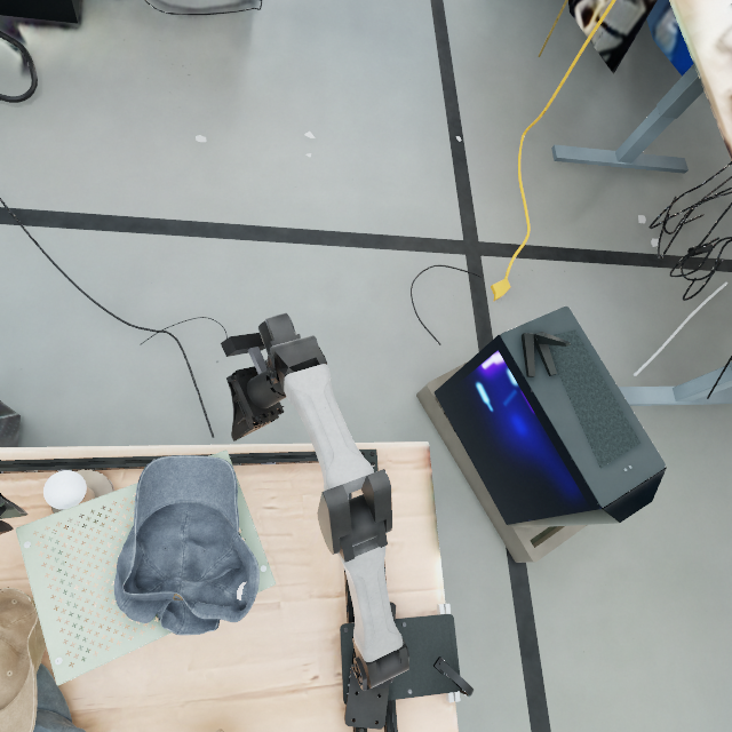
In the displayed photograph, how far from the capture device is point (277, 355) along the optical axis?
2.719 feet

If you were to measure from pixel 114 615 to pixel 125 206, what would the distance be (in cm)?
171.5

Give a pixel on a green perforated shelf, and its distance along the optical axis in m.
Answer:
(62, 661), 0.794 m

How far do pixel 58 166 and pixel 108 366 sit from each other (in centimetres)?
82.7

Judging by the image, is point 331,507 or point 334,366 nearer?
point 331,507

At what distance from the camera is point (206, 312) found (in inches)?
81.39

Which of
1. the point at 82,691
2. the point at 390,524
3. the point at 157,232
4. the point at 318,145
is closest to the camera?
the point at 390,524

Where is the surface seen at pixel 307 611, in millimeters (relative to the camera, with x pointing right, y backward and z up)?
(-106, -1024, -442)

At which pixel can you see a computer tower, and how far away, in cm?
[516,444], 164.9 cm

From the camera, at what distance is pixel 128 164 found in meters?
2.20

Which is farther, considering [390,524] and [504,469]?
[504,469]

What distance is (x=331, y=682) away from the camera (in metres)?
0.99

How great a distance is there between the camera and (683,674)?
200.6 centimetres

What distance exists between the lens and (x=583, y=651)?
6.420ft

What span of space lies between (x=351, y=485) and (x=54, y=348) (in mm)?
1556

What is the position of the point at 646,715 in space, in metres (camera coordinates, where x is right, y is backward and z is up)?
(0.954, -1.931, -1.188)

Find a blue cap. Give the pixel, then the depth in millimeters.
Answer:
(189, 553), 865 millimeters

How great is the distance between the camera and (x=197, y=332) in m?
2.04

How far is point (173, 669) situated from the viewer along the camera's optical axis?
94.9 cm

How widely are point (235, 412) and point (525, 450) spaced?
940 mm
